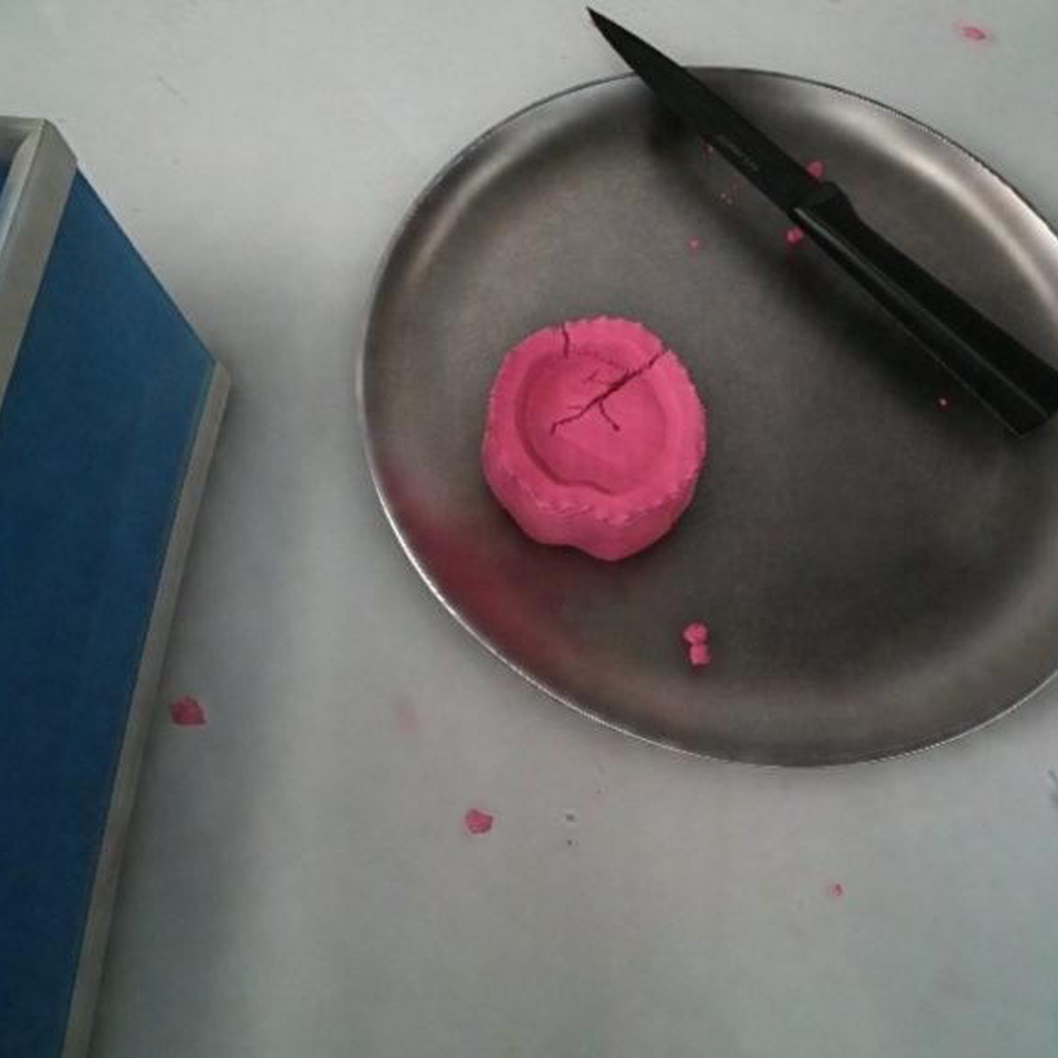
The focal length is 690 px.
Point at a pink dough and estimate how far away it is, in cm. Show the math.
Position in the image: (597, 522)
Opposite edges: (481, 448), (651, 542)
Apparent size = √((651 − 481)² + (542 − 448)²) = 194 px
Physical size ≈ 6.1 cm
Distance from the camera = focal length × physical size / apparent size = 690 × 6.1 / 194 = 21.7 cm
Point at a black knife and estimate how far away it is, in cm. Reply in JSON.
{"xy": [954, 326], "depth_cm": 23.0}
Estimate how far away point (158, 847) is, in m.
0.19
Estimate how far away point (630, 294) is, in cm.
25.1
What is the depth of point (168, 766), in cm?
19.2
